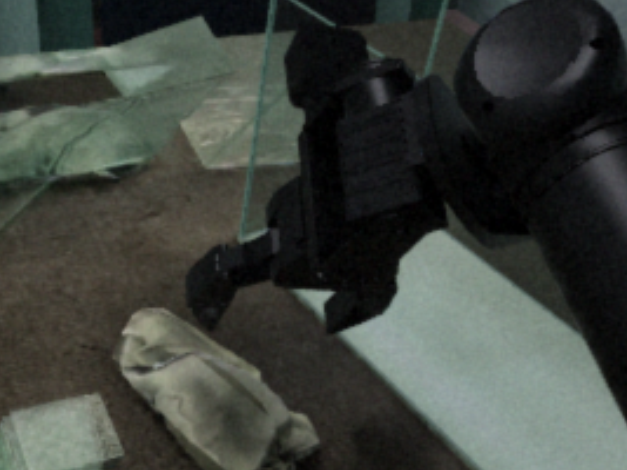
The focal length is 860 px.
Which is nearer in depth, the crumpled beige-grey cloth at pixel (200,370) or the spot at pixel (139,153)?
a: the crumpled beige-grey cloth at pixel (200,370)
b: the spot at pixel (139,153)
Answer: a
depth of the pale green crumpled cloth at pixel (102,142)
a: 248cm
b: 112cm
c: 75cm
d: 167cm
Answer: b
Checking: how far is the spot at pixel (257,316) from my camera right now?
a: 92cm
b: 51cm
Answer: a
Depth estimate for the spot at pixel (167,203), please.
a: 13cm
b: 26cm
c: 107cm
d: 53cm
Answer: c
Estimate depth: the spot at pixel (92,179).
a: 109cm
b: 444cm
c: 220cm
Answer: a
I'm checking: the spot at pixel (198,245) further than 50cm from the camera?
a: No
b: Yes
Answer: b
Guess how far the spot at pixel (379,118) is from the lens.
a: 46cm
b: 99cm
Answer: a
